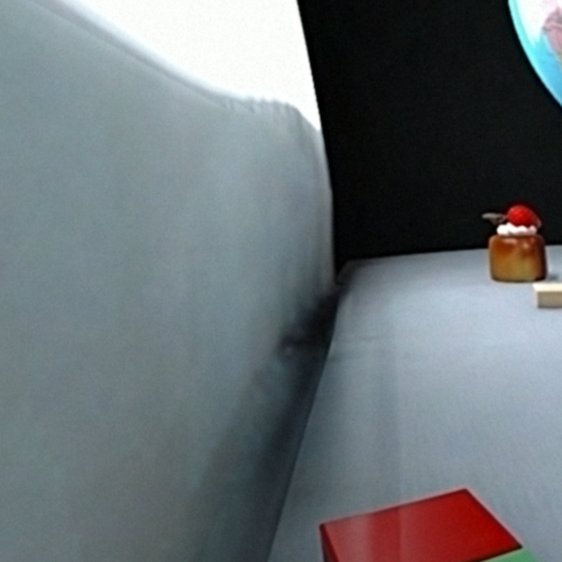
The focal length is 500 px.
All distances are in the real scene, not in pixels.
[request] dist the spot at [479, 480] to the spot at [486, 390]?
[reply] Best guess: 6.5 centimetres.
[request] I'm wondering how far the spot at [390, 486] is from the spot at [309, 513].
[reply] Best guess: 2.2 centimetres.
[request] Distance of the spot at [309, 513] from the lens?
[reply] Around 10.7 centimetres.
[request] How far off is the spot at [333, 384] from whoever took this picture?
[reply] It's about 20.0 centimetres away.
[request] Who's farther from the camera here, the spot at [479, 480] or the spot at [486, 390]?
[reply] My answer is the spot at [486, 390].
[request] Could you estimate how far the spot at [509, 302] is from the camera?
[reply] The depth is 32.3 centimetres.
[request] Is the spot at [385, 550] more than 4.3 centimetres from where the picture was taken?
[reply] Yes
